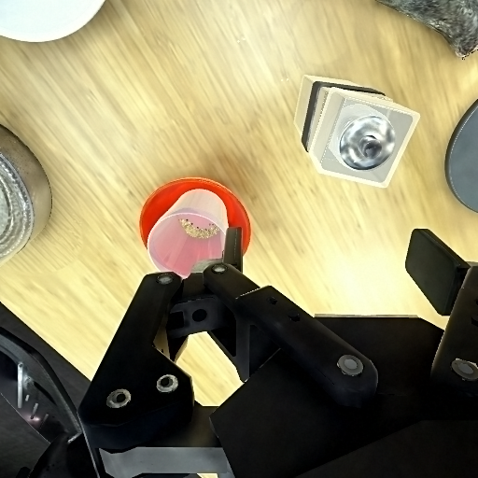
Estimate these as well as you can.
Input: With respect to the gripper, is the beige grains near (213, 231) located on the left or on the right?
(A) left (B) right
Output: A
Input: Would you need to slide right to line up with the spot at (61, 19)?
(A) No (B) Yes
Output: A
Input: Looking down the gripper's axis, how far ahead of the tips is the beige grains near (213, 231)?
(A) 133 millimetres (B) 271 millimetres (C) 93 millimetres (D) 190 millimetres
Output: D
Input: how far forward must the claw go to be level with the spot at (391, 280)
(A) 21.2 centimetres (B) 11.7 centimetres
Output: A
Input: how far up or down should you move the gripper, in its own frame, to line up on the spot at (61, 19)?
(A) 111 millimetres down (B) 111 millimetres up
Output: B
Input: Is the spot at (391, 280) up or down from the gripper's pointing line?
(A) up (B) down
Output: B
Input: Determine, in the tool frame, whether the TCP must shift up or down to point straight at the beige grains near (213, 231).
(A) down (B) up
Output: A
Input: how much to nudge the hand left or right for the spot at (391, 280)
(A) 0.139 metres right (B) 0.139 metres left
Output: A
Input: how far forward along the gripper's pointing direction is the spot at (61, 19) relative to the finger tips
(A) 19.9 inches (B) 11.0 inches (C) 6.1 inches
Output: C
